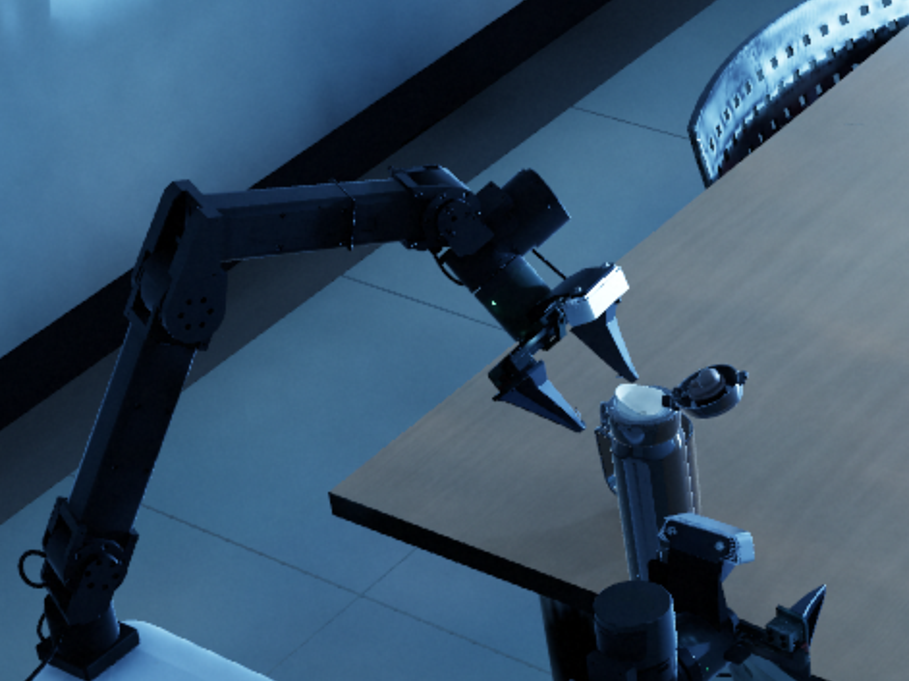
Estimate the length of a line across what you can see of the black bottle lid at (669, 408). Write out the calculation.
True size ≈ 13.0 cm
Edge pixels: (600, 423), (742, 393)
Size in the image = √((742 − 600)² + (423 − 393)²) = 145 px
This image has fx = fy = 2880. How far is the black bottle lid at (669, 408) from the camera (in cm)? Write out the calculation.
Distance from the camera = focal length × true size / size in the image = 2880 × 13.0 / 145 = 258.2 cm
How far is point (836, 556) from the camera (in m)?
2.63
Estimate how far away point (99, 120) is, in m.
4.30
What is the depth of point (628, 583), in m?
2.23
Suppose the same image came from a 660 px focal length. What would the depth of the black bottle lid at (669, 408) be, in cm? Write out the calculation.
Distance from the camera = focal length × true size / size in the image = 660 × 13.0 / 145 = 59.2 cm
